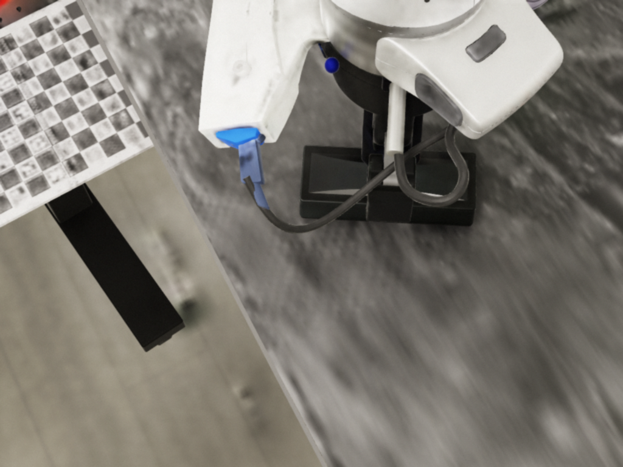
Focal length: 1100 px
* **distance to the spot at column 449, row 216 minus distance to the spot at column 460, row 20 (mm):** 224
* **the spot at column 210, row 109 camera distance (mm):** 563
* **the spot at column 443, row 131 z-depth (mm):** 579
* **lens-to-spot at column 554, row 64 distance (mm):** 543
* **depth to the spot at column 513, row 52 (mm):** 537
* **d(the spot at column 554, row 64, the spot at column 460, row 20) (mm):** 53
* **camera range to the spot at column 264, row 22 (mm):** 573
